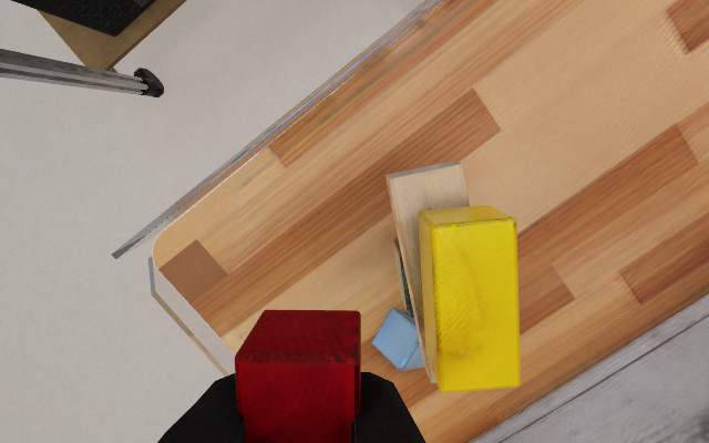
fingertip-to-wooden plank block at column 420, row 189 lateral offset = right by 39 mm
fingertip plane to the yellow block at column 469, row 253 = 26 mm
pre-approach gripper alignment for the yellow block at column 469, row 253 = right by 51 mm, up by 38 mm
the wooden plank block at column 420, row 189 height off gripper centerline, wrist view = up by 55 mm
TCP to the wooden plank block at column 420, row 189 along tool axis = 55 mm
